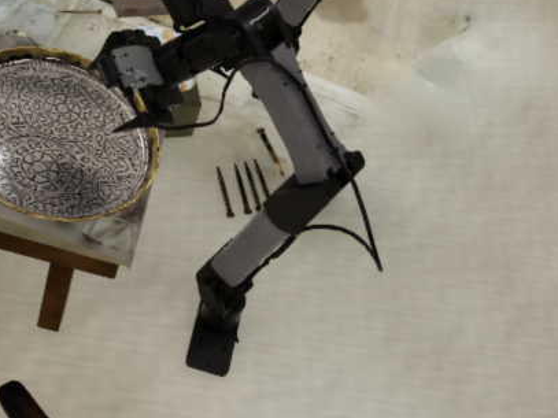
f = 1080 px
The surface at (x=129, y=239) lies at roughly 4.8 feet from the camera.
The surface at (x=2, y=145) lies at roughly 4.8 feet from the camera.
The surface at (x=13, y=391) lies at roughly 5.1 feet from the camera.
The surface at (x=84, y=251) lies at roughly 4.8 feet from the camera.
